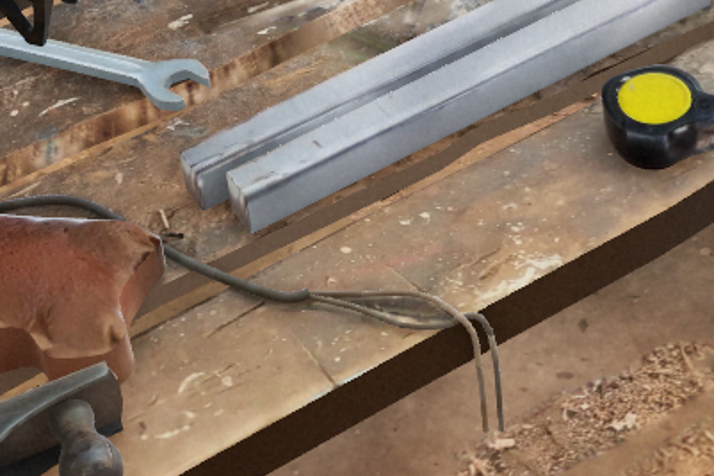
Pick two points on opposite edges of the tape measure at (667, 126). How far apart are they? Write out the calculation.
True span ≈ 7.4 cm
Endpoints: (652, 66), (676, 161)
Span in the image = √((676 − 652)² + (161 − 66)²) = 98 px
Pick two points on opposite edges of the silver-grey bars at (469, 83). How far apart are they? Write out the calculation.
True span ≈ 4.8 cm
Endpoints: (457, 59), (485, 115)
Span in the image = √((485 − 457)² + (115 − 59)²) = 63 px
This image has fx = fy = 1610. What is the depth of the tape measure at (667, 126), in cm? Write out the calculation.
Depth = focal length × true span ÷ span in the image = 1610 × 7.4 ÷ 98 = 121.6 cm
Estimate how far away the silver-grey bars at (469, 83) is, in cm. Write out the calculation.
Depth = focal length × true span ÷ span in the image = 1610 × 4.8 ÷ 63 = 122.7 cm
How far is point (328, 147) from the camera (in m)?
1.149
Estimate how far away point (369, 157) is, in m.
1.170
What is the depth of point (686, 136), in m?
1.150
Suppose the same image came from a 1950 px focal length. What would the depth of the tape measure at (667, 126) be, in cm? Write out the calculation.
Depth = focal length × true span ÷ span in the image = 1950 × 7.4 ÷ 98 = 147.2 cm
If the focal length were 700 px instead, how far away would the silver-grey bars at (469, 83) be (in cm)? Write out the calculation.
Depth = focal length × true span ÷ span in the image = 700 × 4.8 ÷ 63 = 53.3 cm
